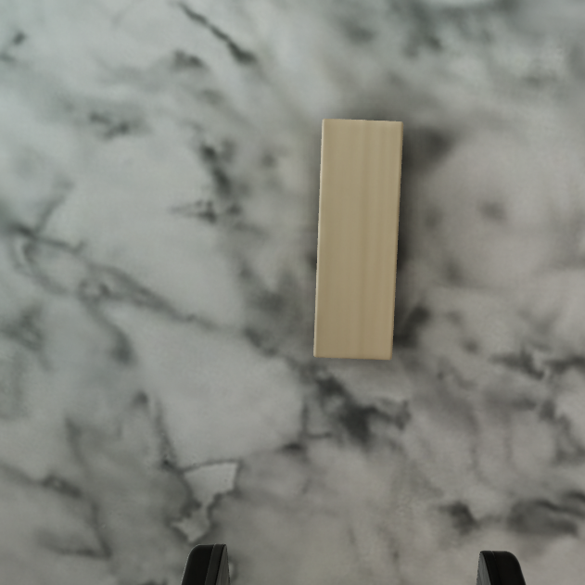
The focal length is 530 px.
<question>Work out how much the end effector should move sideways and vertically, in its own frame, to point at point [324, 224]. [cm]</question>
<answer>0.7 left; 4.2 up</answer>
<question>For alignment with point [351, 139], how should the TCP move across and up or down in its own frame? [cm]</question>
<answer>0.2 right; 6.7 up</answer>
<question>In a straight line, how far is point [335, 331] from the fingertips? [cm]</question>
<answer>7.2</answer>
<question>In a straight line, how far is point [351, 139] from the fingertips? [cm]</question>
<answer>11.1</answer>
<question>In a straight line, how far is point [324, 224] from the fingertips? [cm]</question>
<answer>9.1</answer>
